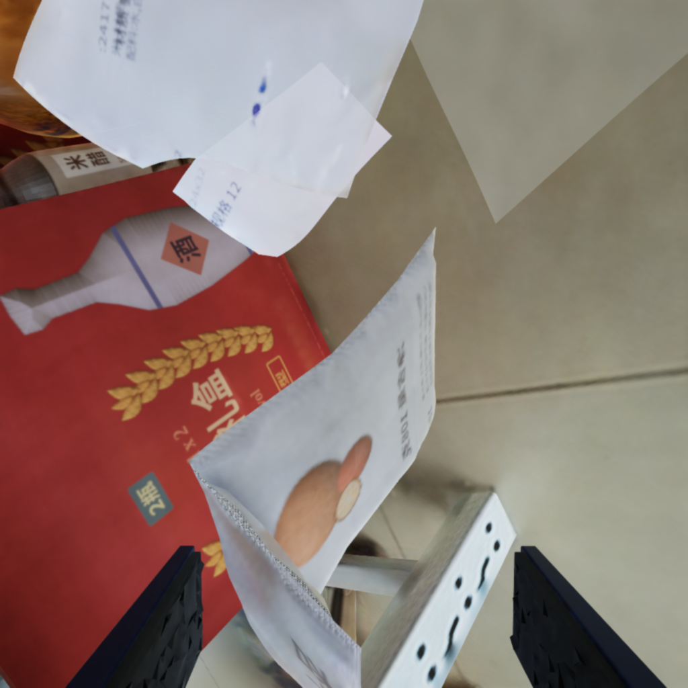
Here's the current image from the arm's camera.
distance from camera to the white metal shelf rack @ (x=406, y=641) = 321 mm
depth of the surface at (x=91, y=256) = 333 mm
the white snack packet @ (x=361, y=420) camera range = 175 mm
